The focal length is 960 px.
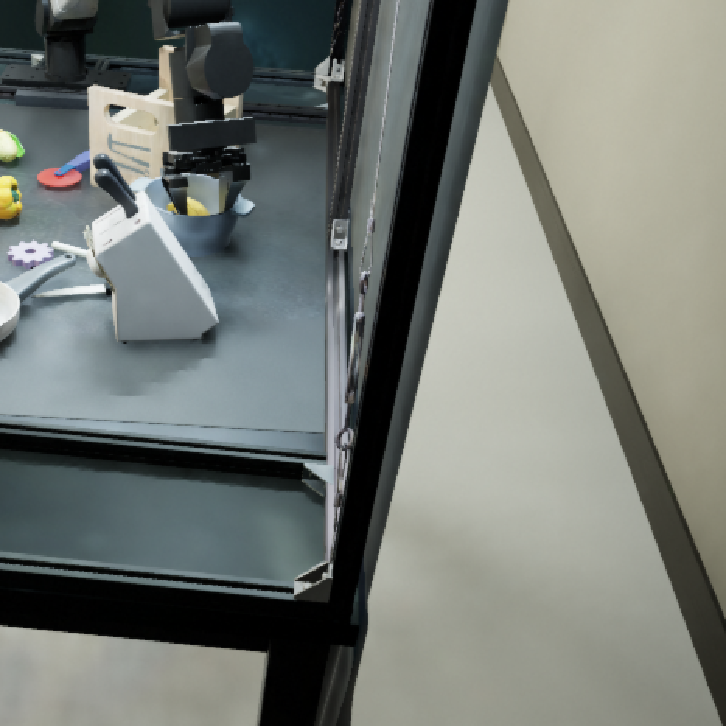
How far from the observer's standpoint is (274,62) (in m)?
1.731

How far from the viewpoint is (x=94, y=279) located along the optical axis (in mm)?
1110

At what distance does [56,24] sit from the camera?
1.471 metres

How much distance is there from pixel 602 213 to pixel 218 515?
211.5 cm

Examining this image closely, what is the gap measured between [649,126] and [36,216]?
1693 millimetres

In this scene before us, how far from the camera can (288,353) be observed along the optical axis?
3.387 feet

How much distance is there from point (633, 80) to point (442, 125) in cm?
228.2

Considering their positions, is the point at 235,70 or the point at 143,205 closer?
the point at 143,205

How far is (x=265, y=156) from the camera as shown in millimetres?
1464

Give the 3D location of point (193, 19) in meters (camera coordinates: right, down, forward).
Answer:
(-0.189, -0.363, 1.099)

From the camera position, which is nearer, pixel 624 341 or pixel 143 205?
pixel 143 205

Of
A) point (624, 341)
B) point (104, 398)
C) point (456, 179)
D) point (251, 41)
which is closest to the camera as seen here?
point (456, 179)

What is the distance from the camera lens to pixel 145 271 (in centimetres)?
96.4

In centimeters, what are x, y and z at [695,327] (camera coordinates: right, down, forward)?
(63.5, -5.4, 207.0)

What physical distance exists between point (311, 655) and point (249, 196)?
0.736 metres

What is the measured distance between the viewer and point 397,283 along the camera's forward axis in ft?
1.909

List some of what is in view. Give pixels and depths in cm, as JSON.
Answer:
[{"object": "white block", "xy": [167, 274], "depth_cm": 97.3}]

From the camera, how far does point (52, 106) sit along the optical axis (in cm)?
152.6
